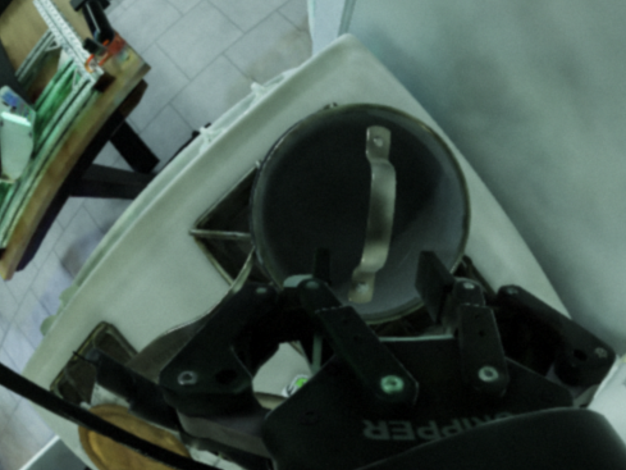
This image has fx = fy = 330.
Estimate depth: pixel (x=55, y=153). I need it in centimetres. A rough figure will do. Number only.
50
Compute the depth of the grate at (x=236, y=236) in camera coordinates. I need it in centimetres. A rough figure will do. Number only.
32
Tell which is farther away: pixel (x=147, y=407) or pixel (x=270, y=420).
pixel (x=147, y=407)
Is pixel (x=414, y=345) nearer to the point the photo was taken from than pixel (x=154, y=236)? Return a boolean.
True
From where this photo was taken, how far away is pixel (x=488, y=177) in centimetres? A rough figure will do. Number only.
39
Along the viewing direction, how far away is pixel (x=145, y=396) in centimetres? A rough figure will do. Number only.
10
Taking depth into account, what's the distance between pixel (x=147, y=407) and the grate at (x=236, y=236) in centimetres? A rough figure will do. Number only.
23
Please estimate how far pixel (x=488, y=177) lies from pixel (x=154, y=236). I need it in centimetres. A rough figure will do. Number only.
43
